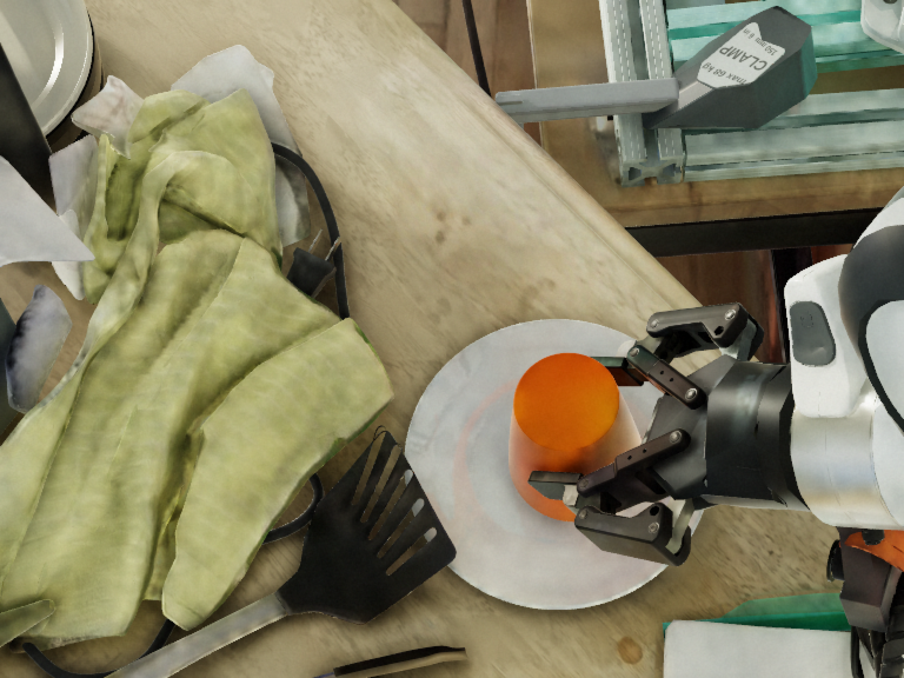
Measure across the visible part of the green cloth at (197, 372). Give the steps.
Physical size ~ 34.3 cm
Opposite edges: (197, 63), (197, 626)
Apparent size = 626 - 63 = 563 px
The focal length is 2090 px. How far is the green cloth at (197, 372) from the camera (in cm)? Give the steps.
Distance = focal length * physical size / apparent size = 2090 * 34.3 / 563 = 127.3 cm
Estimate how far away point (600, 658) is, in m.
1.14
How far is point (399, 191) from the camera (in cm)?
126.0
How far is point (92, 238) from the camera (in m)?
1.12
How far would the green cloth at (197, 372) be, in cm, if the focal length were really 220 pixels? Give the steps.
Distance = focal length * physical size / apparent size = 220 * 34.3 / 563 = 13.4 cm
